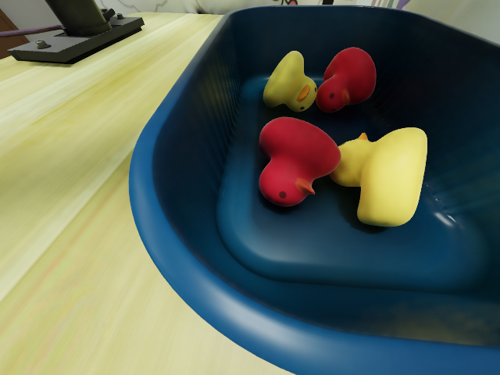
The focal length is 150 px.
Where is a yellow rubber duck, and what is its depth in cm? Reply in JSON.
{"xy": [287, 76], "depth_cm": 12.0}
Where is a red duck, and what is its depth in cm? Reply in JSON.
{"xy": [298, 162], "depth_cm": 7.4}
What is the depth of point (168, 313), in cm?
6.9
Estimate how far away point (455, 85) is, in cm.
9.5
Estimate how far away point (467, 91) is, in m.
0.089
